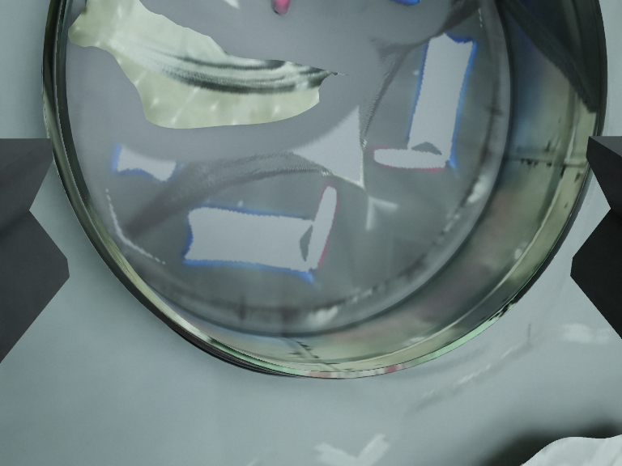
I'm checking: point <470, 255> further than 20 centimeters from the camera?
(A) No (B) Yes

B

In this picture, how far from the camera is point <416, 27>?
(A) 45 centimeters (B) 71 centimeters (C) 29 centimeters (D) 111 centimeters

C

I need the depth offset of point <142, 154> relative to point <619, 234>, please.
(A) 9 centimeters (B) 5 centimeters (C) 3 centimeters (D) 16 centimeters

D

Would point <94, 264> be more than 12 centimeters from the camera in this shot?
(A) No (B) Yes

B

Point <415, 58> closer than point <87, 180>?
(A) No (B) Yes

A

